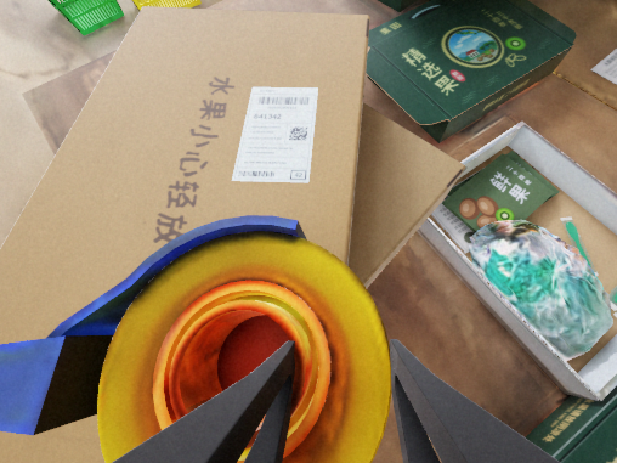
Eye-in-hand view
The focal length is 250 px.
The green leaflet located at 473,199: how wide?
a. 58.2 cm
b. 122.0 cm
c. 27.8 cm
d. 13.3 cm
d. 13.3 cm
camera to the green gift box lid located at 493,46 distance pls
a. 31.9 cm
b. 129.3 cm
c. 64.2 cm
c. 64.2 cm
